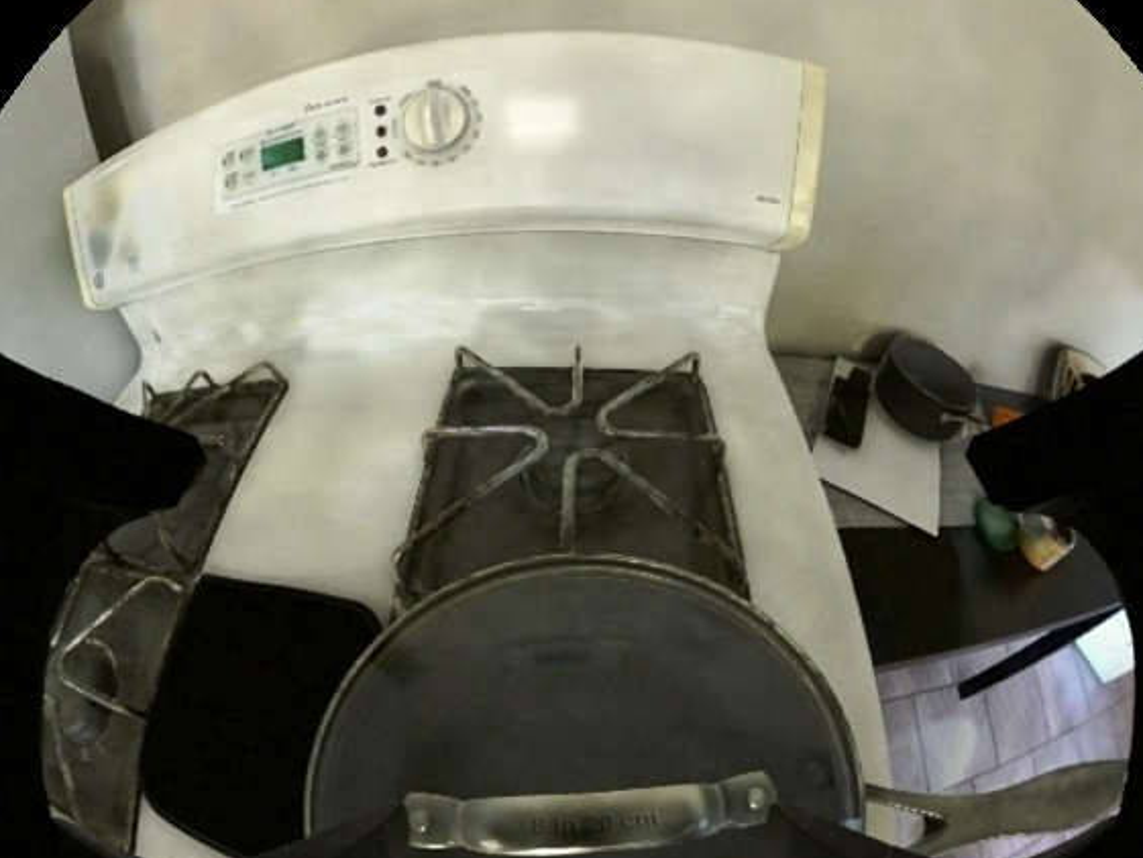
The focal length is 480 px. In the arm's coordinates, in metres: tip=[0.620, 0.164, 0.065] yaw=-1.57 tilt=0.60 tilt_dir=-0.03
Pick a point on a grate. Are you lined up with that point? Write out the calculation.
Grate: pixel (102, 618)
Where the gripper would land, going straight down: (587, 834)
Gap right in the picture ≈ -0.338 m
Gap up in the picture ≈ 0.063 m
Picture right, in the arm's axes = (cos(yaw), sin(yaw)) = (cos(-1.57), sin(-1.57)) = (0.001, -1.000)
Picture up, in the arm's axes = (-sin(yaw), cos(yaw)) = (1.000, 0.001)
Move = gap right * picture right + gap up * picture up = -0.338 * (0.001, -1.000) + 0.063 * (1.000, 0.001) = (0.063, 0.338) m
Goal = tip + move = (0.620, 0.164) + (0.063, 0.338) = (0.683, 0.502) m
Length of the move = sqrt(0.063^2 + 0.338^2) = 0.344 m
Lined up (within 0.02 m)? 0.344 >= 0.02, so no
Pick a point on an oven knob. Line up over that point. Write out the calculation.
Oven knob: pixel (428, 111)
Where the gripper would land, going straight down: (587, 834)
Gap right in the picture ≈ -0.112 m
Gap up in the picture ≈ 0.370 m
Picture right, in the arm's axes = (cos(yaw), sin(yaw)) = (cos(-1.57), sin(-1.57)) = (0.001, -1.000)
Picture up, in the arm's axes = (-sin(yaw), cos(yaw)) = (1.000, 0.001)
Move = gap right * picture right + gap up * picture up = -0.112 * (0.001, -1.000) + 0.370 * (1.000, 0.001) = (0.370, 0.112) m
Goal = tip + move = (0.620, 0.164) + (0.370, 0.112) = (0.990, 0.276) m
Length of the move = sqrt(0.370^2 + 0.112^2) = 0.387 m
Lined up before moving (within 0.02 m)? 0.387 >= 0.02, so no
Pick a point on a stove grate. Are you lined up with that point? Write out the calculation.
Stove grate: pixel (697, 439)
Where the gripper would land, going straight down: (587, 834)
Gap right in the picture ≈ 0.077 m
Gap up in the picture ≈ 0.228 m
Picture right, in the arm's axes = (cos(yaw), sin(yaw)) = (cos(-1.57), sin(-1.57)) = (0.001, -1.000)
Picture up, in the arm's axes = (-sin(yaw), cos(yaw)) = (1.000, 0.001)
Move = gap right * picture right + gap up * picture up = 0.077 * (0.001, -1.000) + 0.228 * (1.000, 0.001) = (0.228, -0.077) m
Goal = tip + move = (0.620, 0.164) + (0.228, -0.077) = (0.848, 0.087) m
Length of the move = sqrt(0.228^2 + (-0.077)^2) = 0.241 m
Lined up (within 0.02 m)? 0.241 >= 0.02, so no
